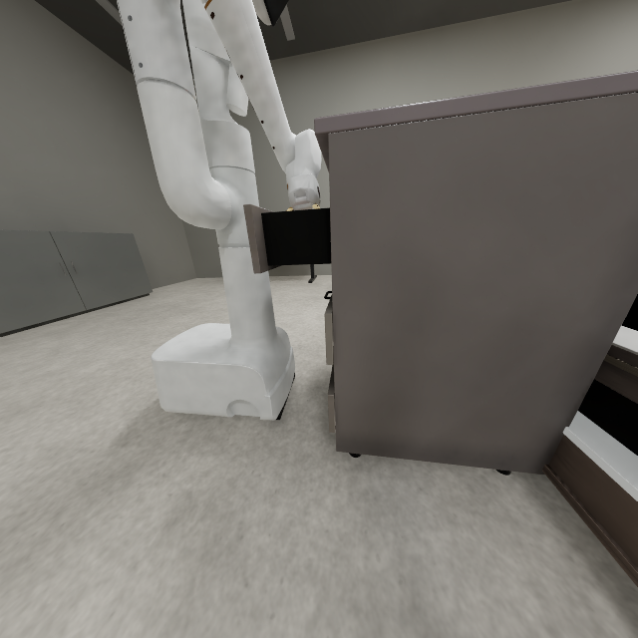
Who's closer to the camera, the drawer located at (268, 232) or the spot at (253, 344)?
The drawer located at (268, 232)

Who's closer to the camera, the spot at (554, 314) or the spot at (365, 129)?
The spot at (365, 129)

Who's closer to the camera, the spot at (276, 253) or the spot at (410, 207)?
The spot at (410, 207)

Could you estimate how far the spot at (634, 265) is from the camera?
360 millimeters

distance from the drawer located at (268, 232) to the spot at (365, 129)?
263 millimeters

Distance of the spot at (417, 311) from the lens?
447 millimeters

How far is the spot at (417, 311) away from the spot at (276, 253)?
346 millimeters

